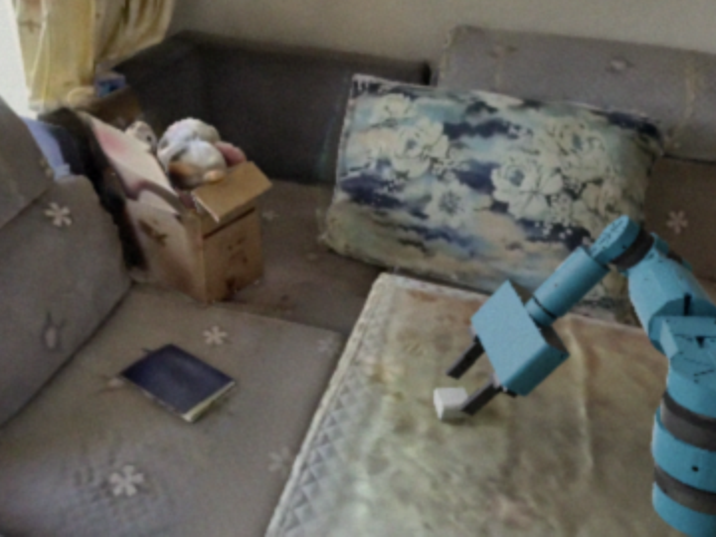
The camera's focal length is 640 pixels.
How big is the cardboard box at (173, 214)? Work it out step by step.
Real size ≈ 44.5 cm
Opposite edges: (170, 285), (179, 121)
Apparent size = √((179 − 170)² + (285 − 121)²) = 164 px
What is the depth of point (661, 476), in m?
0.56
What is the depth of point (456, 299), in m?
1.17
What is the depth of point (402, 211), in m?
1.77
